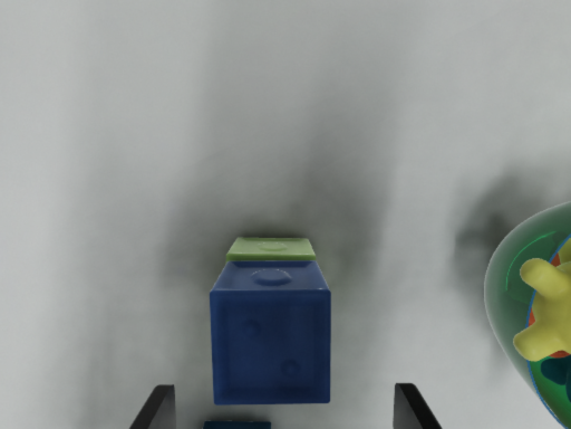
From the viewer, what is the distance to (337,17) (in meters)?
0.23

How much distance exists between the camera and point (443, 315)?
0.853 ft

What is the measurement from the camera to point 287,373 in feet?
0.49

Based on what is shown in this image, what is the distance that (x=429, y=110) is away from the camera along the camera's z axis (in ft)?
0.79

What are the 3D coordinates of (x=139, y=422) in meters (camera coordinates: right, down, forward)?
(-0.042, 0.060, 0.096)

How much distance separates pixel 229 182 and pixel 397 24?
0.539ft

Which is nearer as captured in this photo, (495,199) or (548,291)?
(548,291)

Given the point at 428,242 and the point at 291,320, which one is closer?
the point at 291,320

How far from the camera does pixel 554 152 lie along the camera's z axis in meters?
0.25

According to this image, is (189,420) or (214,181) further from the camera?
(189,420)

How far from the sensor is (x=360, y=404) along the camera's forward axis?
0.877 ft

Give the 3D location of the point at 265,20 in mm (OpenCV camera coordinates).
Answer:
(-14, -136, 232)

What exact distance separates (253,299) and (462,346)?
0.21 m

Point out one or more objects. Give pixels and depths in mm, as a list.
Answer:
- light green toy block (248, 248): 216 mm
- blue toy block (249, 333): 146 mm

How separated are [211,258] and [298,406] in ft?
0.46

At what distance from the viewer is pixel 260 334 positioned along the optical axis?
5.80 inches

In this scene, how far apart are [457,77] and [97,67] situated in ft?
0.84

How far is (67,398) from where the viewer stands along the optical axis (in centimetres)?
26.1
